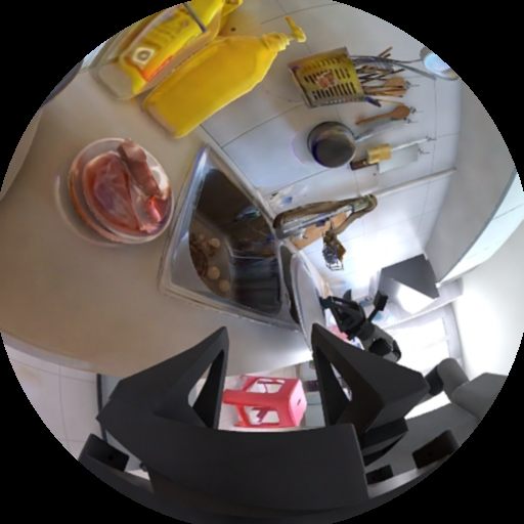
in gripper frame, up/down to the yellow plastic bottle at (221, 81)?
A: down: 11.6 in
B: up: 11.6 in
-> B
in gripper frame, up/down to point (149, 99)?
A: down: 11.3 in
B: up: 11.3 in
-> B
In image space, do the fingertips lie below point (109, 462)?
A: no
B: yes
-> A
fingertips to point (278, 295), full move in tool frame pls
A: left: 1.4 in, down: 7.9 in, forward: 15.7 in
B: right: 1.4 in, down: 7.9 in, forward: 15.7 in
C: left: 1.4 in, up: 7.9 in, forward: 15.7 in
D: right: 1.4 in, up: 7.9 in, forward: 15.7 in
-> B
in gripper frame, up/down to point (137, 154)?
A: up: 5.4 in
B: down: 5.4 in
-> A
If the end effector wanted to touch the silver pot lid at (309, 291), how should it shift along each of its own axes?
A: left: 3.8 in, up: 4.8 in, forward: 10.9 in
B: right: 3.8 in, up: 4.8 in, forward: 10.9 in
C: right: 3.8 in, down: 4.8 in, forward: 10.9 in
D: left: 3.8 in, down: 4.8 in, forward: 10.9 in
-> C
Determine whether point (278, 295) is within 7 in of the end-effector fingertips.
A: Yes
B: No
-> B
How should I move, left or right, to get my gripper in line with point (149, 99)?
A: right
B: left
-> B
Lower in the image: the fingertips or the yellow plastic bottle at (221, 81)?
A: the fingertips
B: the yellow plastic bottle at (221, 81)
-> A
